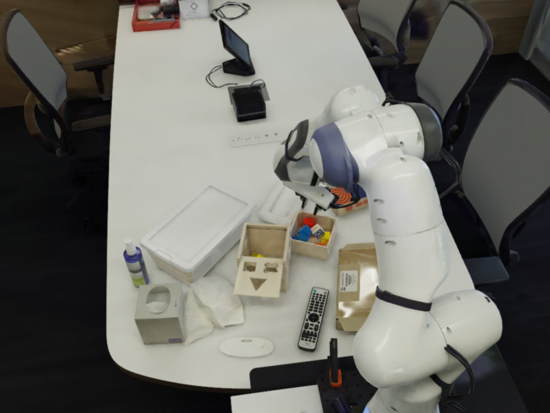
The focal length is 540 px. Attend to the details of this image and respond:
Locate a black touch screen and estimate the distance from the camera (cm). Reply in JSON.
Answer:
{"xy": [234, 64], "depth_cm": 249.9}

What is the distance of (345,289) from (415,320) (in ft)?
2.420

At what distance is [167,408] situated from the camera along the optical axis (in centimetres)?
214.0

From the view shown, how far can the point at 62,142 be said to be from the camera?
95.32 inches

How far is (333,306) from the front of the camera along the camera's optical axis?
156.5cm

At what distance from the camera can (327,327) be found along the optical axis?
1.517 metres

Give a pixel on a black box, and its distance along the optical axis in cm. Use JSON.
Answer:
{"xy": [247, 100], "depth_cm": 220.1}

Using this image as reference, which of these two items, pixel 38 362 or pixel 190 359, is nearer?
pixel 190 359

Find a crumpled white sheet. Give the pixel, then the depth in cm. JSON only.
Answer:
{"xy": [214, 310], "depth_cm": 150.0}

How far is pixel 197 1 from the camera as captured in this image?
2809mm

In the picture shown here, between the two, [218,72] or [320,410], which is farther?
[218,72]

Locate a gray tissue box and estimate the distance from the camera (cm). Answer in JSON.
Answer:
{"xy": [160, 318], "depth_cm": 139.9}

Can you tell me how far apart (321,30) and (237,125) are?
0.881 meters

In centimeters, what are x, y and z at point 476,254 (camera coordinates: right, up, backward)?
(75.4, -18.0, -203.3)

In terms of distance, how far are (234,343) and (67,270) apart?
1.474 meters

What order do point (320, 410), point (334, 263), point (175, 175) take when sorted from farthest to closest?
point (175, 175) > point (334, 263) > point (320, 410)

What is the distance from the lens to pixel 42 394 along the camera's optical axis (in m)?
2.194

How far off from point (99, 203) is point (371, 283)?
175.6 centimetres

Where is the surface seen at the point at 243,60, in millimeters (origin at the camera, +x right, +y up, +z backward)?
(-137, 638, -2372)

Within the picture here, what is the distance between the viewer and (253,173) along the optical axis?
6.508 ft

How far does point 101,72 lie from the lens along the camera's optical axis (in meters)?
2.723

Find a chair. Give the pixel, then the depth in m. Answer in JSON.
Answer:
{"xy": [45, 68], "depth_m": 2.515}

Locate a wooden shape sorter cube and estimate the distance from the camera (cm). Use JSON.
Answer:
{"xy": [250, 275], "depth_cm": 149.2}
